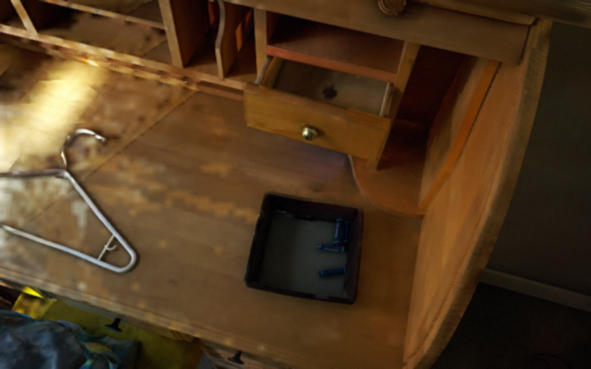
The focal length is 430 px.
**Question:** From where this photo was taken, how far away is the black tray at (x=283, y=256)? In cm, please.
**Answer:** 72.6

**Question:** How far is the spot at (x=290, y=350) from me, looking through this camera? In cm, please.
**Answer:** 64.9

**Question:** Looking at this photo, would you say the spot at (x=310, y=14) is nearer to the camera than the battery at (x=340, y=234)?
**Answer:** yes

